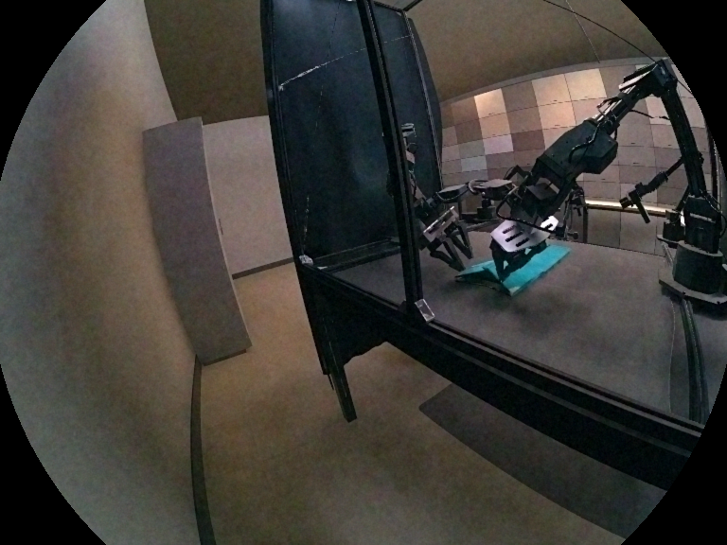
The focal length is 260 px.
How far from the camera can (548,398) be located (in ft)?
0.653

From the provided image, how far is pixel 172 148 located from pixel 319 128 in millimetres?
1239

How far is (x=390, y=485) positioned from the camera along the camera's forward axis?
72.5 centimetres

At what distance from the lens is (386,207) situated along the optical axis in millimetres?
1136

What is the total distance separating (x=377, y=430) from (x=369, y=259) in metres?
0.771

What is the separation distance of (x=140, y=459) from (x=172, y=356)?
0.830 metres

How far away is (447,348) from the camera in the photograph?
0.332 metres

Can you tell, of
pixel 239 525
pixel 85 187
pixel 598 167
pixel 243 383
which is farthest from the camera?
pixel 243 383

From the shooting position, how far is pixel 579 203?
0.895 m

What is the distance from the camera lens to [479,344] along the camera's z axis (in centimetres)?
29.3

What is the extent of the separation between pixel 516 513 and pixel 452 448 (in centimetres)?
39.7

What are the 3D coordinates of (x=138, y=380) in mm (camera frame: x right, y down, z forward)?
(-843, 406, 646)

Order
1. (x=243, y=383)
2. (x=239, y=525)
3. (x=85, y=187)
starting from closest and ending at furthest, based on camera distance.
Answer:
(x=85, y=187)
(x=239, y=525)
(x=243, y=383)

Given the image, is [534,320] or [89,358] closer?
[534,320]

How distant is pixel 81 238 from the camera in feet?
1.552

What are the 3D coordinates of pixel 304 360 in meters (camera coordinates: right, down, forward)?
(-0.401, 0.593, 1.650)

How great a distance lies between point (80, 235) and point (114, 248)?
0.938 ft

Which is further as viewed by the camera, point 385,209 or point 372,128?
point 385,209

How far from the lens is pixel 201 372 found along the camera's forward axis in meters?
1.567

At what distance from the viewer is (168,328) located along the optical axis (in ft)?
4.028

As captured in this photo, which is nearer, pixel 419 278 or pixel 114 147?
pixel 419 278

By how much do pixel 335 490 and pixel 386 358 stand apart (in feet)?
2.970

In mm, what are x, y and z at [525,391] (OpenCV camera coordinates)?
(179, 131, 225)
